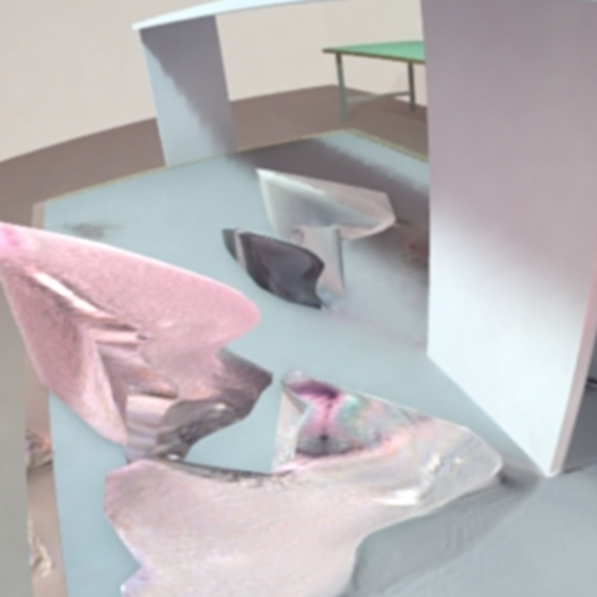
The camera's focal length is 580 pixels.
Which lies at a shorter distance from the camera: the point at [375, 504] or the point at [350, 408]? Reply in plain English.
The point at [375, 504] is nearer.

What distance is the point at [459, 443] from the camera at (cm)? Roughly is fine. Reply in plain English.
The camera is 50 centimeters from the point at [459, 443].

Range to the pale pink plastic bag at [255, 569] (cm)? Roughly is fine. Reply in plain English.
The depth is 40 centimeters.

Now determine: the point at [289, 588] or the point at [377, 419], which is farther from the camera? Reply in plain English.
The point at [377, 419] is the more distant one.

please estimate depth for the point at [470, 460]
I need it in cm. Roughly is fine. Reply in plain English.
Looks like 48 centimeters.

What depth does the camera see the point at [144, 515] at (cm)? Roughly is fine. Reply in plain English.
Looks like 47 centimeters.

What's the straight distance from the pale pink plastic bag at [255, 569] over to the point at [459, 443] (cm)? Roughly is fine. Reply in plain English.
~21 centimeters

